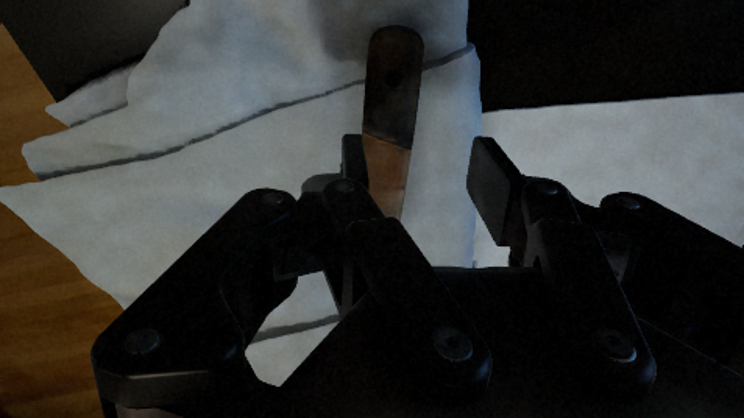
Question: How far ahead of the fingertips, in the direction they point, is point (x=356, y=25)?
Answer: 4.3 centimetres

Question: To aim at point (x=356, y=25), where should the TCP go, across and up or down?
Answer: Left by 1.9 centimetres; up by 3.9 centimetres

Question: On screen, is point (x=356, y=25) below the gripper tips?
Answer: No

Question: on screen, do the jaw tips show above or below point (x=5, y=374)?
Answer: Above

